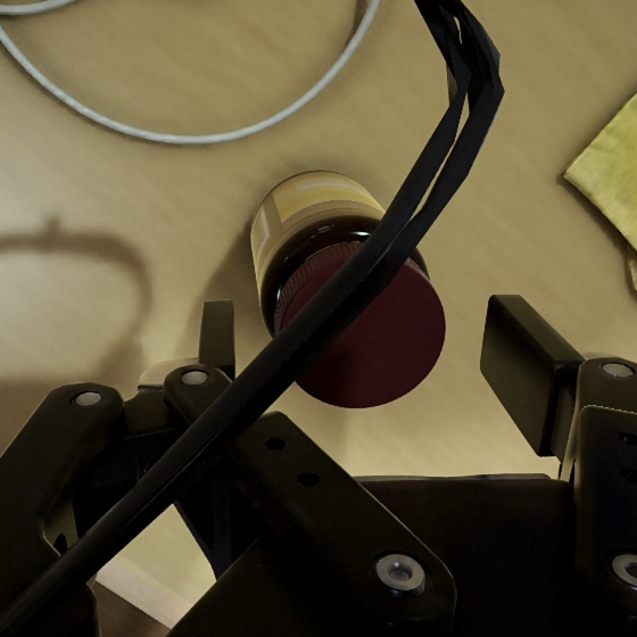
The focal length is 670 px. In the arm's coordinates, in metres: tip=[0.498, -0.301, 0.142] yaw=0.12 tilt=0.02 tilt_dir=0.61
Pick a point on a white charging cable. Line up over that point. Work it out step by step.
White charging cable: pixel (374, 3)
Where the gripper would land: (315, 239)
Error right in the image ≈ 0.015 m
Error up in the image ≈ 0.076 m
Image right, in the arm's axes = (cos(yaw), sin(yaw)) = (cos(0.12), sin(0.12)) = (0.993, 0.120)
Image up, in the arm's axes = (-sin(yaw), cos(yaw)) = (-0.120, 0.993)
Move = error right × image right + error up × image up = 0.015 × (0.993, 0.120) + 0.076 × (-0.120, 0.993) = (0.006, 0.077) m
New position = tip + move = (0.498, -0.301) + (0.006, 0.077) = (0.504, -0.224) m
Distance to move = √(0.006² + 0.077²) = 0.077 m
Lined up before the move (within 0.02 m)? 0.077 ≥ 0.02, so no
